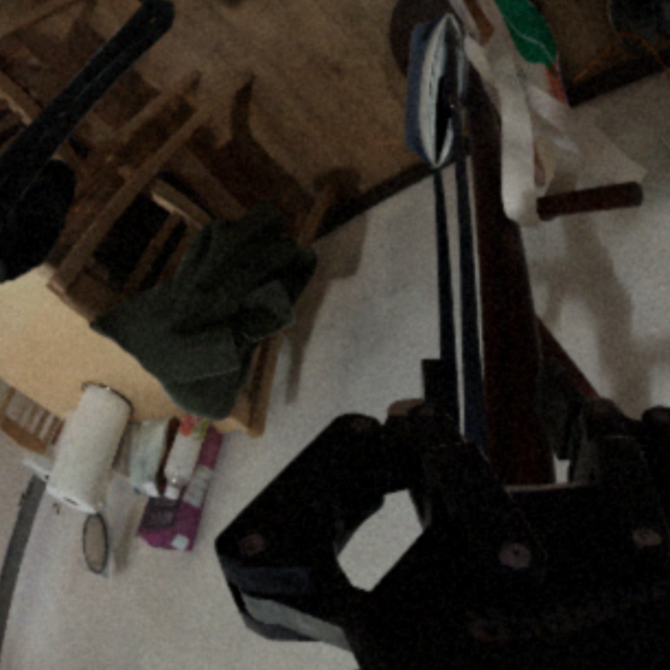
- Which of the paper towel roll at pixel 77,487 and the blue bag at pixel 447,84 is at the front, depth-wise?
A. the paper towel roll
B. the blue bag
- B
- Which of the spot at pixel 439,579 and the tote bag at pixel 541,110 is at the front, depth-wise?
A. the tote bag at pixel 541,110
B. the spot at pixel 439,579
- B
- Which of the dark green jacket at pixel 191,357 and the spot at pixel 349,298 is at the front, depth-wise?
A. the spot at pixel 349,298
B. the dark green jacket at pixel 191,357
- B
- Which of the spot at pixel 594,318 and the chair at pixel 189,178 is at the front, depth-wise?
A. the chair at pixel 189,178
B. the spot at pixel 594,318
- B
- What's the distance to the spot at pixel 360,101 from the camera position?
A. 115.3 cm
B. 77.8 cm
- A
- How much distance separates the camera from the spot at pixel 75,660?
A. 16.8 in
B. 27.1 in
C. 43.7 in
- C
